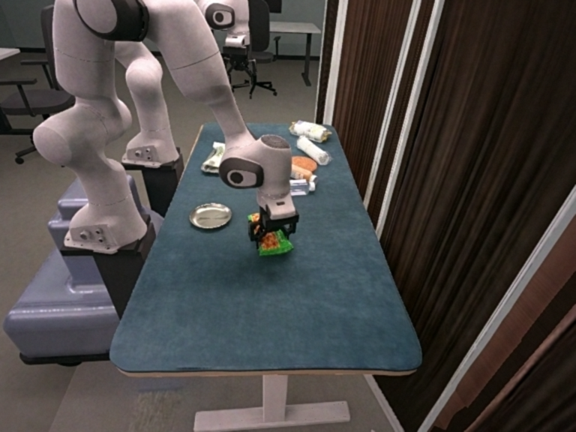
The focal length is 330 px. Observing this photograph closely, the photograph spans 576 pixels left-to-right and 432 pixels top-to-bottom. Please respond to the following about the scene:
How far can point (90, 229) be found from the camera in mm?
930

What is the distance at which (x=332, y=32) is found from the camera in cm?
182.6

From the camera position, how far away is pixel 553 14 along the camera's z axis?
0.544 meters

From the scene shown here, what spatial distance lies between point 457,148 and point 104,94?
0.816 meters

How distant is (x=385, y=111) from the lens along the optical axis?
4.625 feet

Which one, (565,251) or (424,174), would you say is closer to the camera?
(565,251)

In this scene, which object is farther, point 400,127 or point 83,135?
point 400,127

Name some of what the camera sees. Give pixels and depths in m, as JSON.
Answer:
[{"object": "metal plate", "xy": [223, 214], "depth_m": 1.132}, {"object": "white straws", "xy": [314, 151], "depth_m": 1.465}]

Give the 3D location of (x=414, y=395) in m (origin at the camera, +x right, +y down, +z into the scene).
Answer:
(0.430, 0.611, 1.131)

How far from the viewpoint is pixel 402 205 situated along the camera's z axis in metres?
1.016

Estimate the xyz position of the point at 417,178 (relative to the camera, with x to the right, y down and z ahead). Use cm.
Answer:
(36.3, -10.6, 93.3)

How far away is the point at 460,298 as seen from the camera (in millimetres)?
866

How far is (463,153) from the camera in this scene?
77.6 centimetres

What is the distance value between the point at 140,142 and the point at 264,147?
2.550 feet

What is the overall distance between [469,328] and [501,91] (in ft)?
1.892

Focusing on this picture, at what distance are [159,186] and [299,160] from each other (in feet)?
2.015

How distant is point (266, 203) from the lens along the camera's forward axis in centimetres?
83.3
